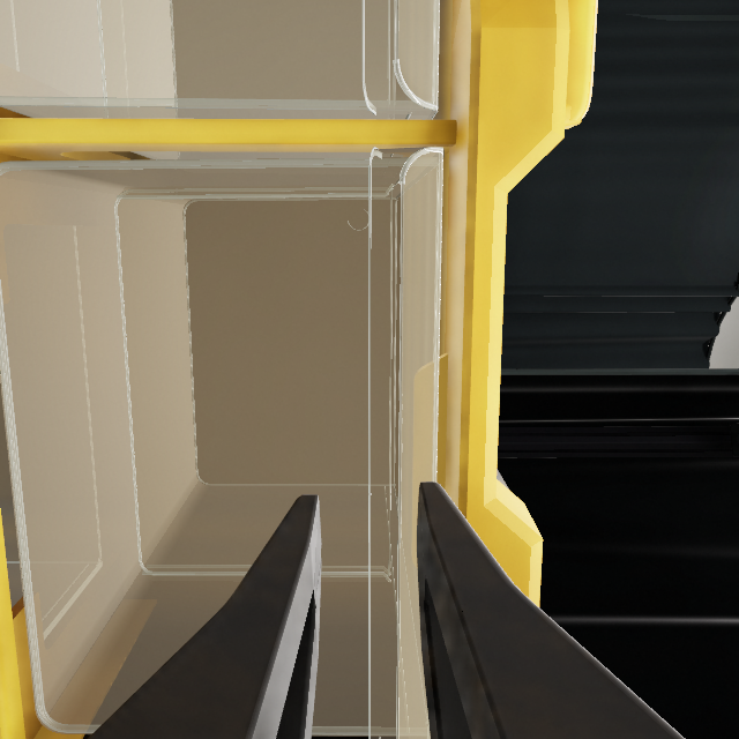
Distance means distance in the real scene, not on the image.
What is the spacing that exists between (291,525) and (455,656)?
0.033m

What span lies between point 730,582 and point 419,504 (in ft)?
5.729

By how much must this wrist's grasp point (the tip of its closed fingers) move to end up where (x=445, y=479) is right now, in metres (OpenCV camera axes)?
(0.014, -0.004, 0.014)

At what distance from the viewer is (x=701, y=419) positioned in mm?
1680

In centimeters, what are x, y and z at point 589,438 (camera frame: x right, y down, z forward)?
(46.2, 14.4, 145.9)

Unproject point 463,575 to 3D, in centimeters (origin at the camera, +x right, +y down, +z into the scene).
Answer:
(1.1, 2.4, 8.0)

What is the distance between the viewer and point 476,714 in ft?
0.212

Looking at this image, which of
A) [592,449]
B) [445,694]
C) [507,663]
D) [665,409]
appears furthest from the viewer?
[665,409]

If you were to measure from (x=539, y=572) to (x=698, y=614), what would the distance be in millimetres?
1678

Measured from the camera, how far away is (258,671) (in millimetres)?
67

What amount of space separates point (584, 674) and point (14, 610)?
12.0 centimetres

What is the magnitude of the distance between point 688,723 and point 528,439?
2.039 ft

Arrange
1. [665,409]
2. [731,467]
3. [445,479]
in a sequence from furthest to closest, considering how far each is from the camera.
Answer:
[731,467]
[665,409]
[445,479]

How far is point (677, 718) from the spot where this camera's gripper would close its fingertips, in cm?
152.6

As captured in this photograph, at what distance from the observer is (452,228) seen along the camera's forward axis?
12.0 cm

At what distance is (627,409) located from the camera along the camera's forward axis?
1.616m

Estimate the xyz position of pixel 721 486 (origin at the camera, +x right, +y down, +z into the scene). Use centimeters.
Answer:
(89.5, 29.8, 176.8)

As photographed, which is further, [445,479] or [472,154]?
[445,479]

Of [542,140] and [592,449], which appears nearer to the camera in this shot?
[542,140]

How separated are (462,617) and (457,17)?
0.093 m

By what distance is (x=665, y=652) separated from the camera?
142.8cm

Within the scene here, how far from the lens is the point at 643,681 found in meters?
1.401

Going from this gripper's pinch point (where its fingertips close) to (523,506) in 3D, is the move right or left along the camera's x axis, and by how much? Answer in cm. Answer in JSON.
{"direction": "right", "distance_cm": 3.0}

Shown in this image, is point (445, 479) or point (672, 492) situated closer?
point (445, 479)

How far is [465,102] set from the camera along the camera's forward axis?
10.8 centimetres

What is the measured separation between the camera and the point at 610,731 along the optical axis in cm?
5.5

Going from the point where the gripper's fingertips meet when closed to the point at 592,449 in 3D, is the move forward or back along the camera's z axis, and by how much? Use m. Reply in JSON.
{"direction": "forward", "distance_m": 1.360}
